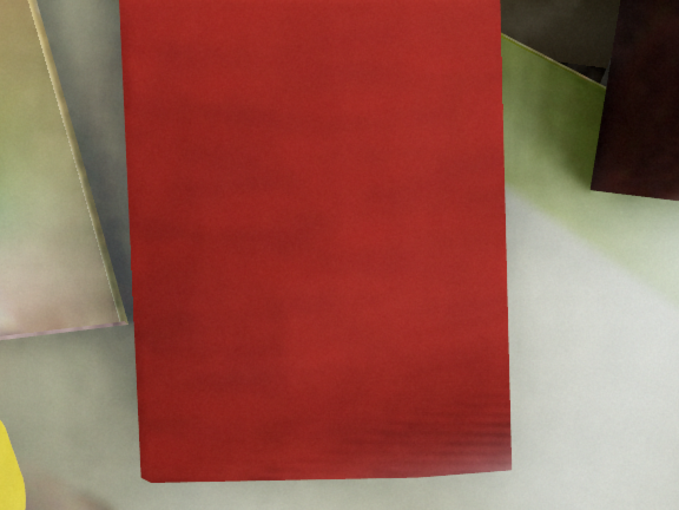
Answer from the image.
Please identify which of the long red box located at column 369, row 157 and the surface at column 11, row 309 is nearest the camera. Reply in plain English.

The long red box located at column 369, row 157 sits closer.

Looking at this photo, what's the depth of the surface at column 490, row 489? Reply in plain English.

Around 15.0 centimetres.

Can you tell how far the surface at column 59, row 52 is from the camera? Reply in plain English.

Approximately 14.8 centimetres.

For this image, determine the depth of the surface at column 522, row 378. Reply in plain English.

14.9 centimetres from the camera.

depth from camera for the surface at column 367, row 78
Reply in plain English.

The camera is 11.8 centimetres from the surface at column 367, row 78.

